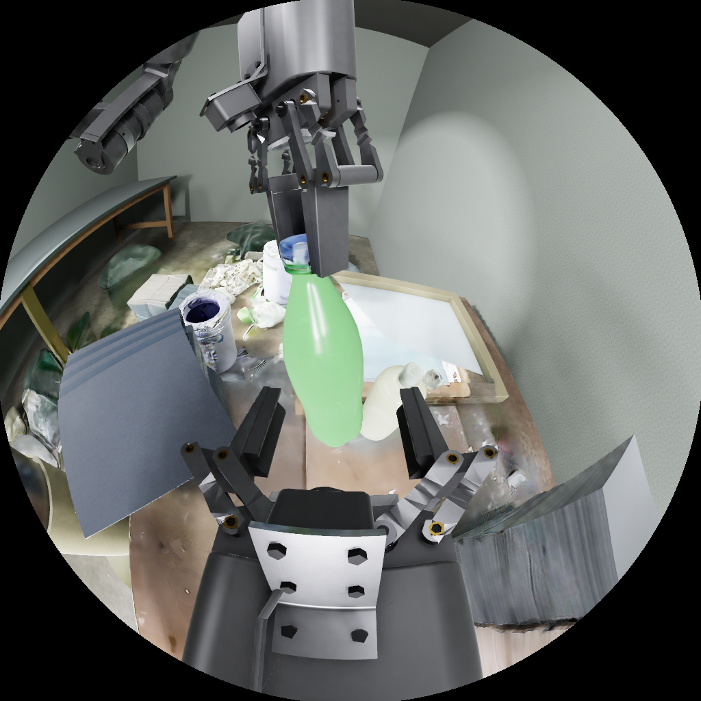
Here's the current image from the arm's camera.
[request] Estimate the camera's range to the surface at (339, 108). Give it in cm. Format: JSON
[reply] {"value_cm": 8.1}
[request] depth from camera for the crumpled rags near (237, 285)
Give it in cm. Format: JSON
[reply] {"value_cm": 65.1}
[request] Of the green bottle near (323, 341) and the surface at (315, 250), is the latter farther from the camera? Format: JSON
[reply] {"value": false}
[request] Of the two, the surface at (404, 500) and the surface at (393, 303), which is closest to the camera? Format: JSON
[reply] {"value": "surface at (404, 500)"}
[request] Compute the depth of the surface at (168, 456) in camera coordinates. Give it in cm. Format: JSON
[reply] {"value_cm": 14.8}
